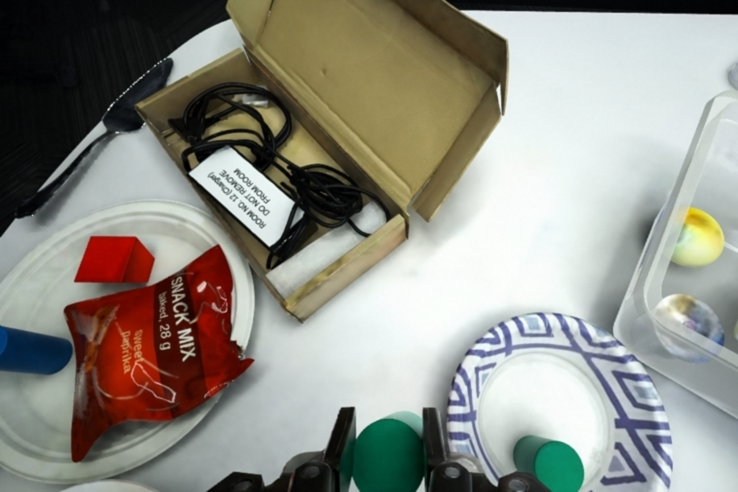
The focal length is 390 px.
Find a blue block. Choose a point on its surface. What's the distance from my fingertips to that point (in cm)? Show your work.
Where the fingertips would meet: at (389, 428), depth ~ 16.2 cm
Blue block: at (20, 355), depth ~ 27.8 cm
Ahead = object depth - fingertip depth = 27.8 - 16.2 = 11.6 cm
Right of the fingertips ~ -27.0 cm
Down from the fingertips ~ 0.6 cm
Total distance = sqrt(ahead**2 + right**2 + down**2) = sqrt(11.6**2 + (-27.0)**2 + 0.6**2) = 29.4 cm
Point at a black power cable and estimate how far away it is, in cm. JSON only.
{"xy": [188, 127], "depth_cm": 38.7}
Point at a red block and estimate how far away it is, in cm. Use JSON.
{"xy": [101, 256], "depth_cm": 32.2}
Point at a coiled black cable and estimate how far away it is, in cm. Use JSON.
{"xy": [297, 173], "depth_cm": 35.3}
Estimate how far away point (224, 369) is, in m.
0.284
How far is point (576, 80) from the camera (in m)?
0.438
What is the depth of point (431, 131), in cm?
31.0
